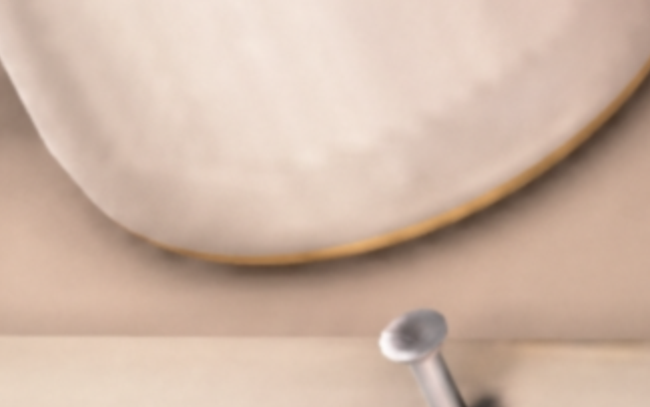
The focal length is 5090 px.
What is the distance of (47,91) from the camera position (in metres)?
0.612

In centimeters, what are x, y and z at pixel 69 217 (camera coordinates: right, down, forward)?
(-3.2, 0.2, 64.2)

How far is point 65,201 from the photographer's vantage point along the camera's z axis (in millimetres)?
645

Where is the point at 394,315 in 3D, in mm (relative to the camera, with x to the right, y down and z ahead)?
(8, 13, 605)

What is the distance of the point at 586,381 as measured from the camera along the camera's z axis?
55.8 cm

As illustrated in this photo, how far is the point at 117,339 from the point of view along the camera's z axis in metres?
0.593

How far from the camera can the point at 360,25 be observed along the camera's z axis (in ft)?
1.931

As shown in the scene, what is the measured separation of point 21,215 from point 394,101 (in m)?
0.070

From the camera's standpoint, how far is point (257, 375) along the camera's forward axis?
57.9cm

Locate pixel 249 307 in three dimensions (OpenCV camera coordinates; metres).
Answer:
(-0.009, 0.013, 0.616)

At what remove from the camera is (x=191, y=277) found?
2.048 feet

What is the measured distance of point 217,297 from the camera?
0.619m

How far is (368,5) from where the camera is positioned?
23.12 inches

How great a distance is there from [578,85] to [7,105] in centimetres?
9.3

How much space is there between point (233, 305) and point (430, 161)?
0.033 metres
